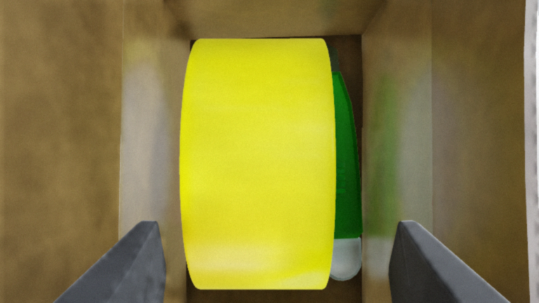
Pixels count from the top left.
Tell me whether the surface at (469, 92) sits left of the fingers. Nope
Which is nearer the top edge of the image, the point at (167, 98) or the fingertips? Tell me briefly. The point at (167, 98) is closer to the top edge than the fingertips.
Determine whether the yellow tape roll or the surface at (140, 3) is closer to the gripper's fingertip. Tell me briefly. The yellow tape roll — that one's closer.
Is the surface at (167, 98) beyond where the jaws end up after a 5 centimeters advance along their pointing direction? Yep
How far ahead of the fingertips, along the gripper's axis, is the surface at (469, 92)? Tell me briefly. The surface at (469, 92): 3.4 centimeters.
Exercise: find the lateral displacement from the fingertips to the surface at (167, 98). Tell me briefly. I'd say 4.1 centimeters left.
